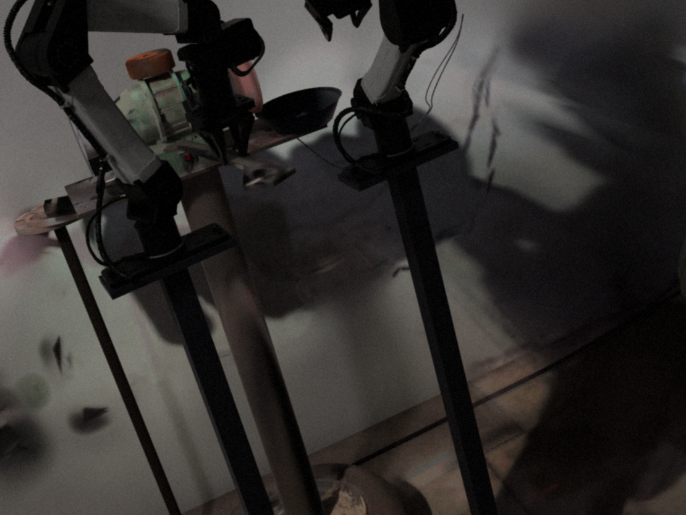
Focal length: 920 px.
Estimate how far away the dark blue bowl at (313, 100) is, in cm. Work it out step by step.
True size ≈ 16.2 cm
Edge pixels: (262, 121), (338, 102)
Size in pixels = √((338 − 262)² + (121 − 102)²) = 78 px
Distance = focal length × true size / size in pixels = 920 × 16.2 / 78 = 191.1 cm
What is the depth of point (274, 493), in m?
2.46
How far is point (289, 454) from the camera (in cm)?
222.1
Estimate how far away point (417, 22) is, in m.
1.36
